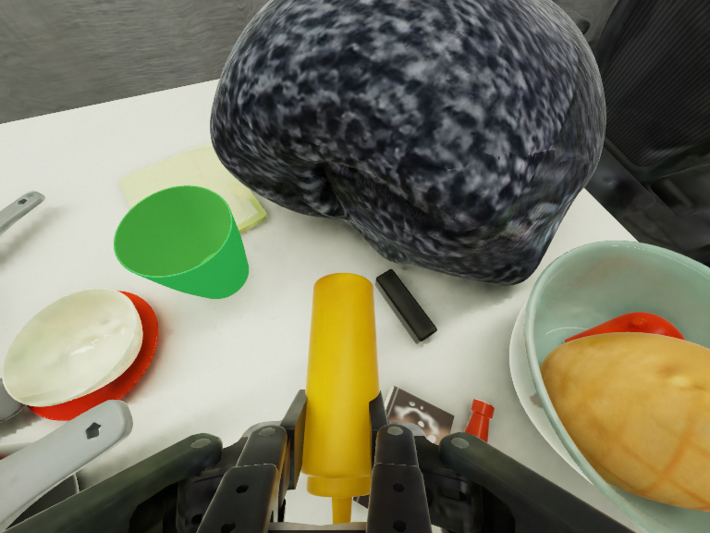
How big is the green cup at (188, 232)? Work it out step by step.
Physical size ≈ 7.9 cm
Endpoints: (170, 288), (203, 187)
Apparent size = √((203 - 170)² + (288 - 187)²) = 106 px
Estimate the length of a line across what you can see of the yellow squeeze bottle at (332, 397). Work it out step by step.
Physical size ≈ 2.8 cm
Endpoints: (307, 396), (371, 399)
Apparent size = √((371 - 307)² + (399 - 396)²) = 64 px
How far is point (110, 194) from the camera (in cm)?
29.5
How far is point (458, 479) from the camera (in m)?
0.074
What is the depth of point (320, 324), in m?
0.131
